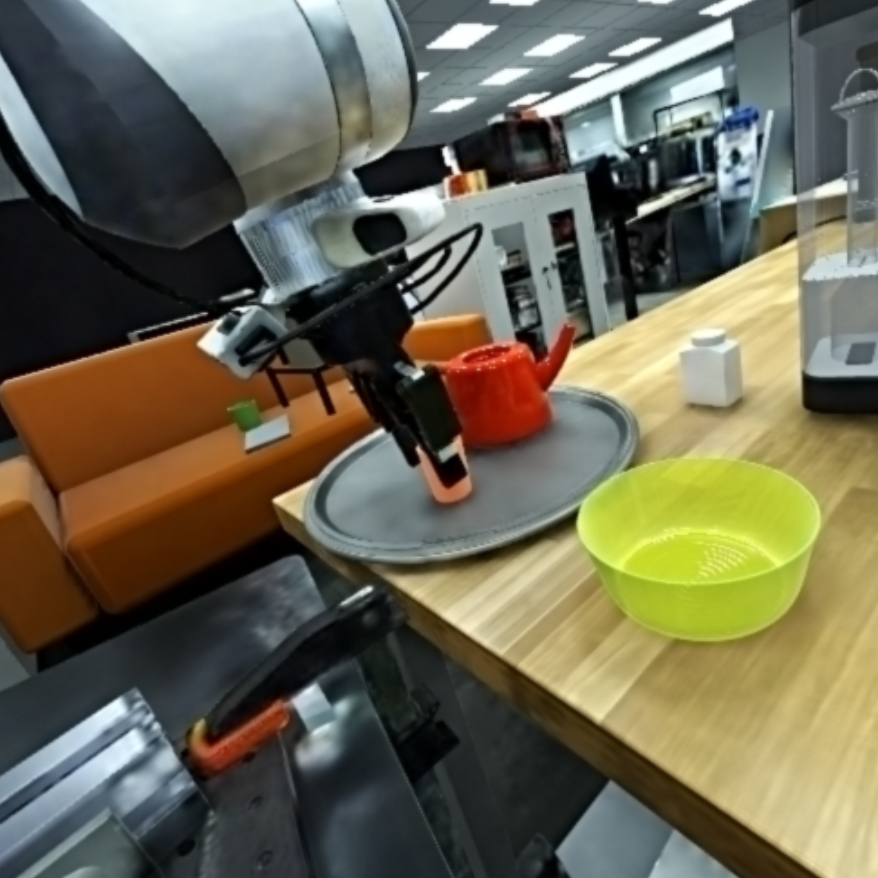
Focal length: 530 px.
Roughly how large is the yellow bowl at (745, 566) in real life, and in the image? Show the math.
Real size ≈ 11.3 cm
Edges: (585, 549), (812, 549)
Size in the image = 812 − 585 = 227 px
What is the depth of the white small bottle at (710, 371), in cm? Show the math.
Real size ≈ 5.9 cm
Edges: (709, 345), (713, 406)
Size in the image = √((713 − 709)² + (406 − 345)²) = 61 px
Depth = focal length × real size ÷ size in the image = 530 × 5.9 ÷ 61 = 51.3 cm
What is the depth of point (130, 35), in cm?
18.8
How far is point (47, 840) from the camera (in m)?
0.169
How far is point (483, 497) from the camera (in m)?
0.444
